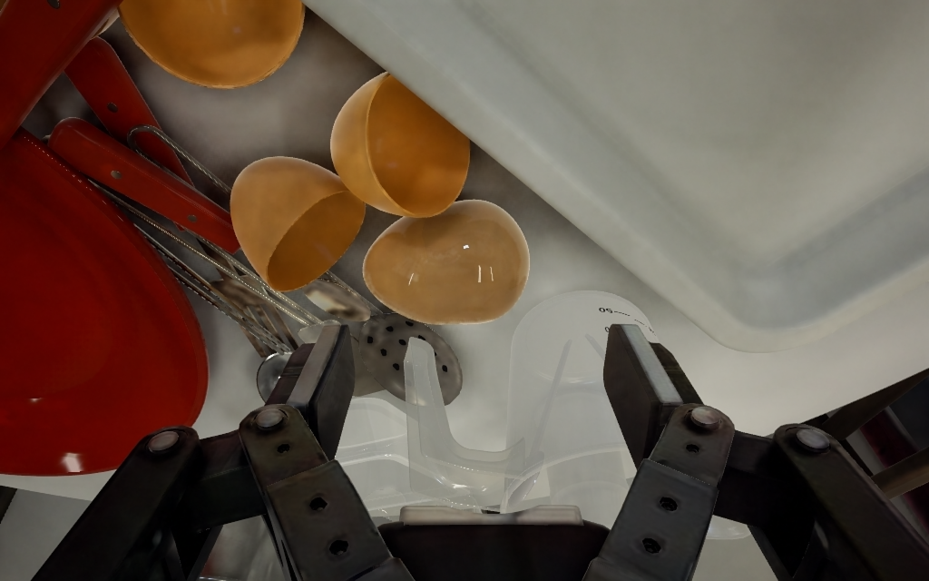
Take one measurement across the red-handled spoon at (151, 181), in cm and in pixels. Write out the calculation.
Real size ≈ 1.5 cm
Edges: (139, 202), (160, 168)
Size in the image = √((160 - 139)² + (202 - 168)²) = 40 px
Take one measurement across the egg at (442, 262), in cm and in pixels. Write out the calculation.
Real size ≈ 6.0 cm
Edges: (363, 264), (529, 260)
Size in the image = √((529 - 363)² + (264 - 260)²) = 166 px
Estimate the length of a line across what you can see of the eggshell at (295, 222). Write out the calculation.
Real size ≈ 4.8 cm
Edges: (243, 170), (335, 262)
Size in the image = √((335 - 243)² + (262 - 170)²) = 130 px
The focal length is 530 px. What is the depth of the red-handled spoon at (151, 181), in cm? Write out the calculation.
Distance = focal length · real size / size in the image = 530 · 1.5 / 40 = 19.9 cm
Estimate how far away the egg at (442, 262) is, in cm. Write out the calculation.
Distance = focal length · real size / size in the image = 530 · 6.0 / 166 = 19.2 cm
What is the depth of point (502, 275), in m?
0.179
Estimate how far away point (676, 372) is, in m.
0.132
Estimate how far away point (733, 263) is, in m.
0.220
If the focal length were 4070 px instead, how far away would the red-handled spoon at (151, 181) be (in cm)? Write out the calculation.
Distance = focal length · real size / size in the image = 4070 · 1.5 / 40 = 152.6 cm
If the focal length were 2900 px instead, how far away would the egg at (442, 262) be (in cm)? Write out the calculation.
Distance = focal length · real size / size in the image = 2900 · 6.0 / 166 = 104.8 cm
